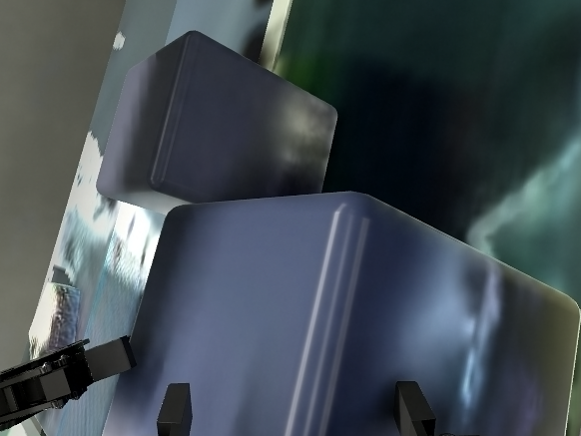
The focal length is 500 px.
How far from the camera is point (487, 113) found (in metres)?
0.41

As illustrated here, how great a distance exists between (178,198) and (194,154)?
41 millimetres

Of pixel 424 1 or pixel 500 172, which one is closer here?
pixel 500 172

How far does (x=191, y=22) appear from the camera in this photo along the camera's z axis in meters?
0.98

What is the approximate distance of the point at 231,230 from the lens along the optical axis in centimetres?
22.7

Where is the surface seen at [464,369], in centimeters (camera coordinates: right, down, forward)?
(7.1, 6.2, 20.9)

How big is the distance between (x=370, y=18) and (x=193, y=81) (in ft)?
0.77

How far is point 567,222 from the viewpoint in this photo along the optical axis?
34.1 centimetres

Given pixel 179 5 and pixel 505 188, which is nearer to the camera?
pixel 505 188

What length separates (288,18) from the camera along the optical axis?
700 mm

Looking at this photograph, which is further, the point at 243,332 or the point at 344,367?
the point at 243,332

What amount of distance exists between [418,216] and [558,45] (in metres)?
0.16

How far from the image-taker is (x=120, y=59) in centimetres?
147.5

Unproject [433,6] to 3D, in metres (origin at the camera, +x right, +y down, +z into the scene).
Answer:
(0.136, -0.202, 0.491)

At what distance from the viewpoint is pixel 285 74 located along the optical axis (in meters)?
0.67

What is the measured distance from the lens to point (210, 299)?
0.22 meters

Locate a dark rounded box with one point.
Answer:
(212, 148)

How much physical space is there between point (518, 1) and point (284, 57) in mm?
327
